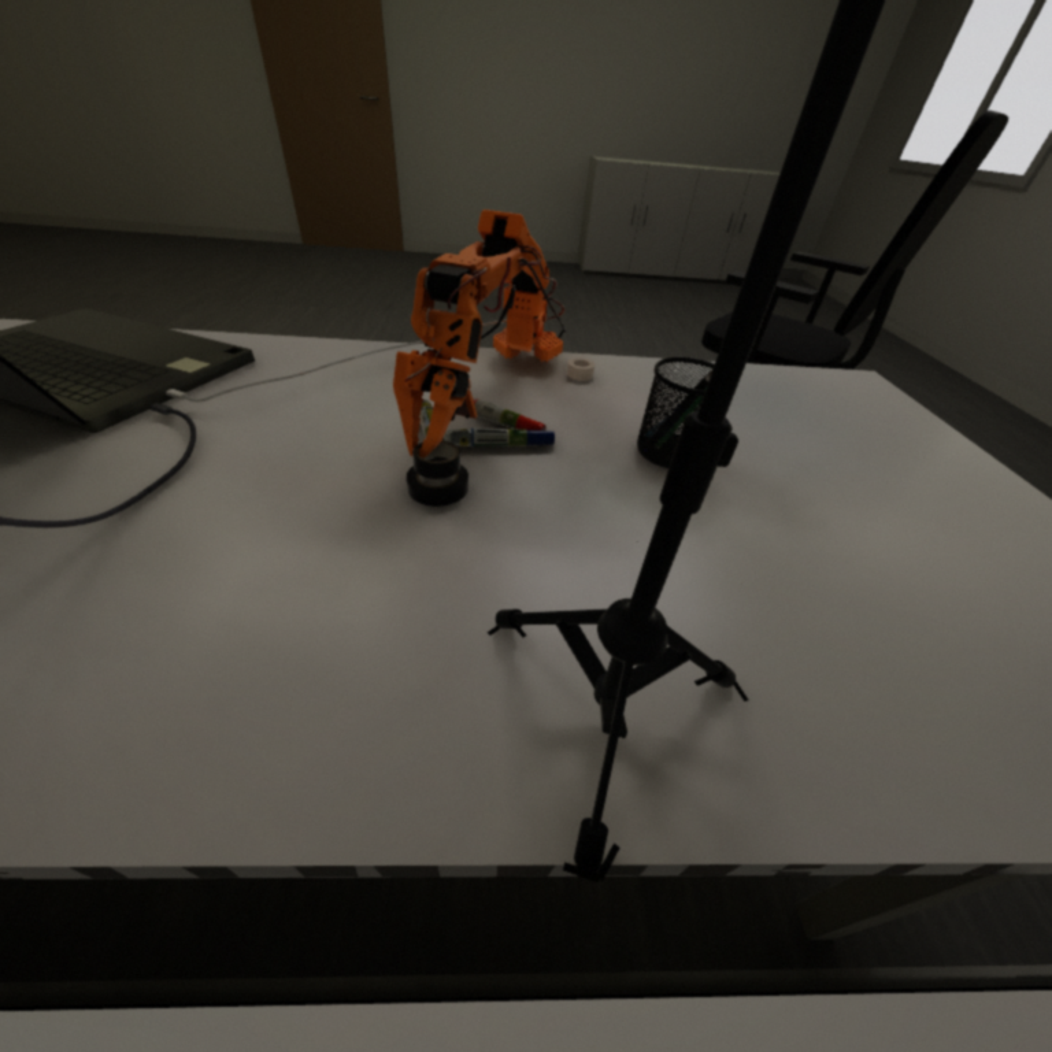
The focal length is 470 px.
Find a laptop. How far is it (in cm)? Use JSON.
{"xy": [76, 370], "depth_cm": 60.9}
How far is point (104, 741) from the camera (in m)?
0.29
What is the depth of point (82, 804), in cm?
26.4
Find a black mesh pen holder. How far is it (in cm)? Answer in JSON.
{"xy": [663, 459], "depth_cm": 57.0}
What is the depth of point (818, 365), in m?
1.55
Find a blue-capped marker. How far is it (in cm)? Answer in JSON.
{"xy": [467, 437], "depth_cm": 55.2}
